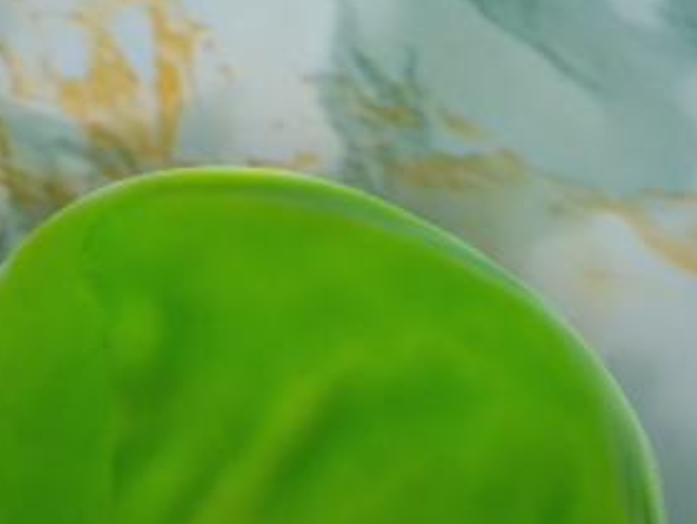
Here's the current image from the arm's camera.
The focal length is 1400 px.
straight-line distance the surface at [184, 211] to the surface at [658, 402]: 0.091 metres.
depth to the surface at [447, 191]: 0.188 metres.
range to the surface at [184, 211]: 0.123 metres.
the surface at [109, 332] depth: 0.115 metres.
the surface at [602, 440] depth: 0.123 metres.
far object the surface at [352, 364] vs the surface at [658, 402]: The surface at [658, 402].
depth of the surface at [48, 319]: 0.118 metres.
